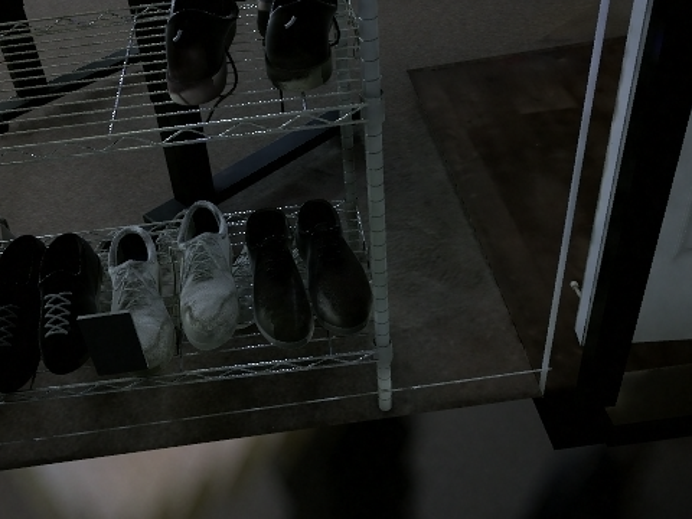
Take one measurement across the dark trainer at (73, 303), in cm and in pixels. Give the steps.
Real span ≈ 9.7 cm
Opposite edges: (41, 303), (99, 303)
Apparent span = 99 - 41 = 58 px
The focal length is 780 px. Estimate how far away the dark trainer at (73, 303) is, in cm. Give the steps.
Distance from the camera = focal length × real span / apparent span = 780 × 9.7 / 58 = 130.4 cm
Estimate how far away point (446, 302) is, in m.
1.496
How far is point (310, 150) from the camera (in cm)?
195.6
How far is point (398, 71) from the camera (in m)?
2.222
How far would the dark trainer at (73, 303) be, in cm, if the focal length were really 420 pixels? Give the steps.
Distance from the camera = focal length × real span / apparent span = 420 × 9.7 / 58 = 70.2 cm
